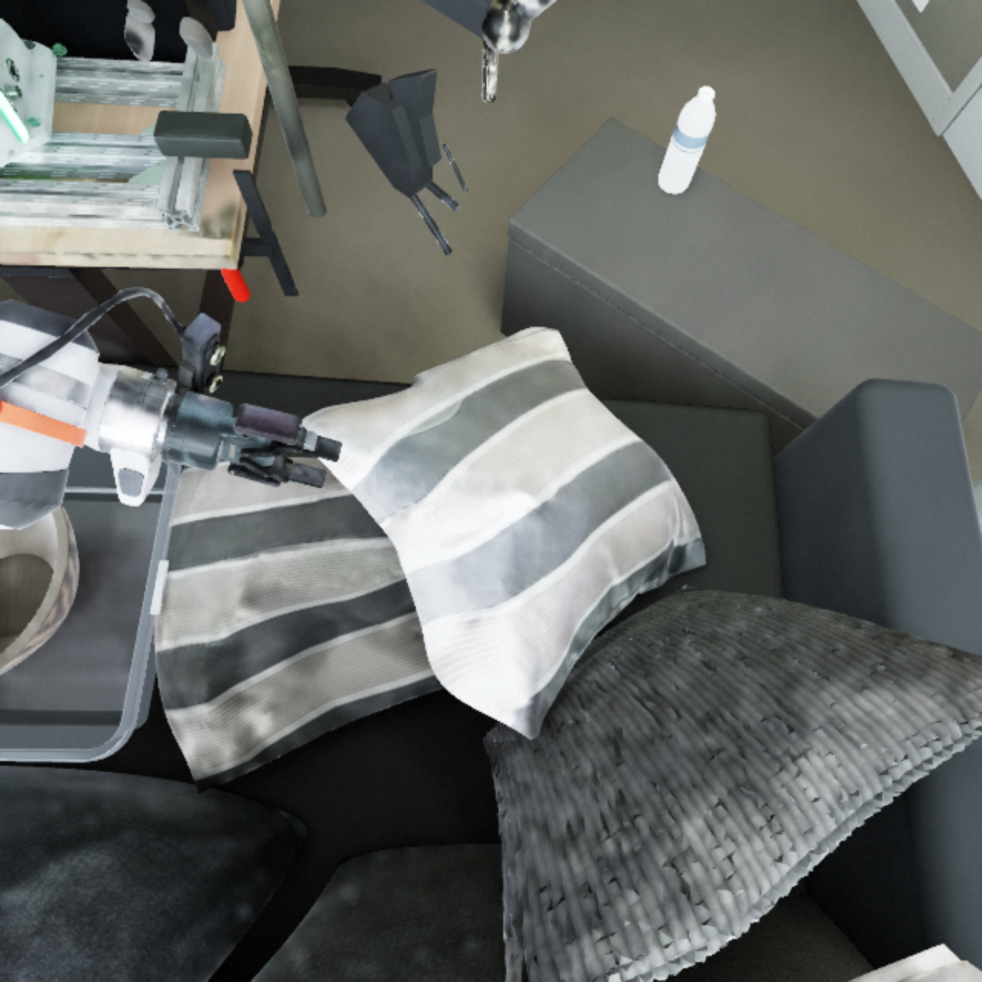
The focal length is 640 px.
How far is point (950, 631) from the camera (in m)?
0.71
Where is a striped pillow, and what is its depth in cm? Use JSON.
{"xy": [505, 573], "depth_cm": 67.8}
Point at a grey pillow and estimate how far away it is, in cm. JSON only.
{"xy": [642, 817], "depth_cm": 50.7}
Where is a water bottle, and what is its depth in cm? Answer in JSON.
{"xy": [675, 160], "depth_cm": 121.3}
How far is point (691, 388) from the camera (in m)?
1.29
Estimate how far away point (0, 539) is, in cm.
89.9
